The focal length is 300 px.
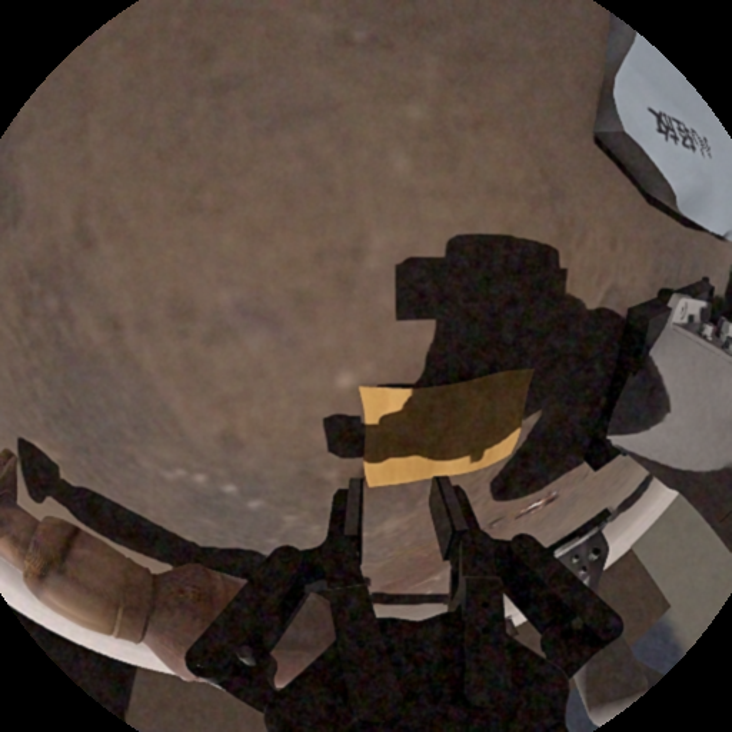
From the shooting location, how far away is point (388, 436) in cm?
15.7

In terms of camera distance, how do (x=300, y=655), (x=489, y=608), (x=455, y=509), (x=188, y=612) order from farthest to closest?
(x=300, y=655) → (x=188, y=612) → (x=455, y=509) → (x=489, y=608)

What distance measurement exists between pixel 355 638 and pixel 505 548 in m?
0.07

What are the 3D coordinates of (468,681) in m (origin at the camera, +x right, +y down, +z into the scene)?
(0.024, 0.075, 0.038)

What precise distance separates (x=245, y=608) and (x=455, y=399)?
13.4 centimetres

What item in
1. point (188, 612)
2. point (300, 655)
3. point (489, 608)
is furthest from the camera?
point (300, 655)

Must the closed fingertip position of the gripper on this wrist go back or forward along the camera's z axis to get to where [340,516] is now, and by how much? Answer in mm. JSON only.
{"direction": "back", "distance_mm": 19}

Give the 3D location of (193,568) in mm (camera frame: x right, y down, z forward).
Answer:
(-145, 171, 179)

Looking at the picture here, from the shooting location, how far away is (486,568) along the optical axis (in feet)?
0.26

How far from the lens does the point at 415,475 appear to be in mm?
177

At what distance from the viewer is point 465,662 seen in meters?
0.04

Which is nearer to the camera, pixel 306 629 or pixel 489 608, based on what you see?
pixel 489 608

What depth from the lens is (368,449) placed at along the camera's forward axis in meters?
0.16

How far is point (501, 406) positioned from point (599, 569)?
0.53 metres

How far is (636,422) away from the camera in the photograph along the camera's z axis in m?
0.16

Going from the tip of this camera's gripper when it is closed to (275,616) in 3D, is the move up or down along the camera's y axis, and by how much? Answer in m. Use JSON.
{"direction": "down", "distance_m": 0.017}

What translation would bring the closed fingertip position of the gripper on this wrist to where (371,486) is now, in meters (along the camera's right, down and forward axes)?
(-0.012, 0.014, 0.047)

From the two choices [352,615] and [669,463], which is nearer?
[352,615]

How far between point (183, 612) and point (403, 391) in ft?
0.74

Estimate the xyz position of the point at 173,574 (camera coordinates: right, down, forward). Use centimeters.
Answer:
(-15.9, 17.2, 16.6)

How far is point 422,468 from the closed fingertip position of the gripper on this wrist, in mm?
47

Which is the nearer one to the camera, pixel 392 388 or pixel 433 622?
pixel 433 622

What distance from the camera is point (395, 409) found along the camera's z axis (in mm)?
148

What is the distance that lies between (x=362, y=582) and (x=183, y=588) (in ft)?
0.62

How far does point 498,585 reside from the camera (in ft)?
0.22

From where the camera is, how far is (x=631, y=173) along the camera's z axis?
108 millimetres

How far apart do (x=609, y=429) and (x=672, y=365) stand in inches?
3.23
